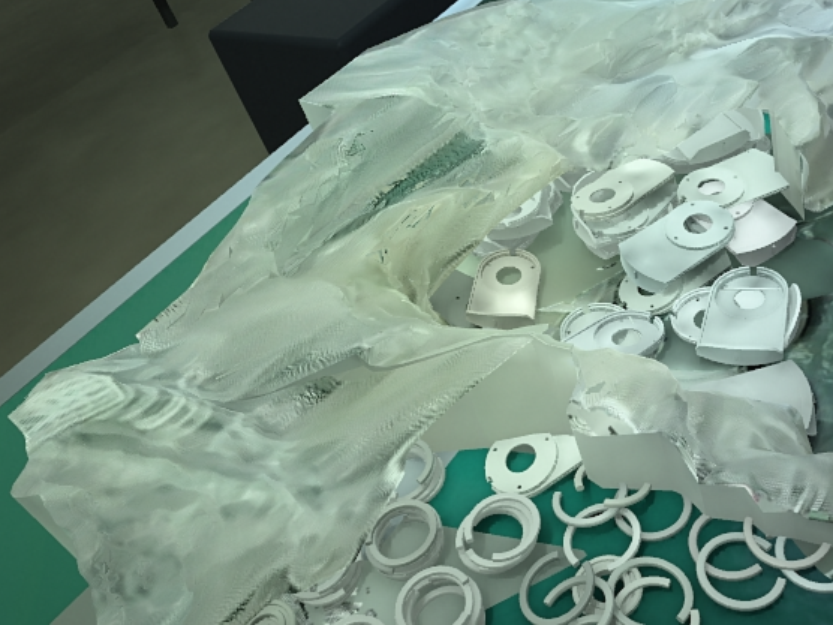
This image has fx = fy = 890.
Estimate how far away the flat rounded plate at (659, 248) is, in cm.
67.5
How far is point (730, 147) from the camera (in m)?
0.745
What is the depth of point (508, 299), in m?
0.716
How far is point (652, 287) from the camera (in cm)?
67.4
